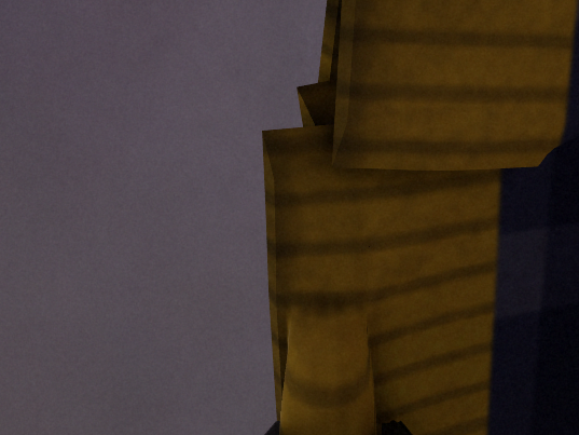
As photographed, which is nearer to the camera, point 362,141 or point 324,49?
point 362,141

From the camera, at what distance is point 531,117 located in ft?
0.44

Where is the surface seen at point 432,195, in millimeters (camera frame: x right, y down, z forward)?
(19, -3, 134)

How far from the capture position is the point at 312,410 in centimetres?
12.7

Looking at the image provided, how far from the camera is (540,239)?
142 mm

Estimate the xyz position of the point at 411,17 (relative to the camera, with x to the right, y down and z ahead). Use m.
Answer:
(0.015, -0.025, 0.126)

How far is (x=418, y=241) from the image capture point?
0.14 metres

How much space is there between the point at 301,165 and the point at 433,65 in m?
0.02

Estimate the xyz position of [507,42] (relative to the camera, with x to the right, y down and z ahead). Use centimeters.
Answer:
(2.9, -2.3, 13.0)

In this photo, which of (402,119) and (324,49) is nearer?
(402,119)

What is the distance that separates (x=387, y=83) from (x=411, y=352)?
1.56 inches

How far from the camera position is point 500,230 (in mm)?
139

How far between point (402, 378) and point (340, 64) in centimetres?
4.7

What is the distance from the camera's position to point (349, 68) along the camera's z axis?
126 millimetres

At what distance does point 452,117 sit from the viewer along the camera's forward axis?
0.13 m

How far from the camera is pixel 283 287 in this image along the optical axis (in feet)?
0.44

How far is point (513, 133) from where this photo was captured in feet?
0.44

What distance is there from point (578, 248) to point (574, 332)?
0.01 m

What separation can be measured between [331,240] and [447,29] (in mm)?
31

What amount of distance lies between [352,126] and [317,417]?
0.04 metres
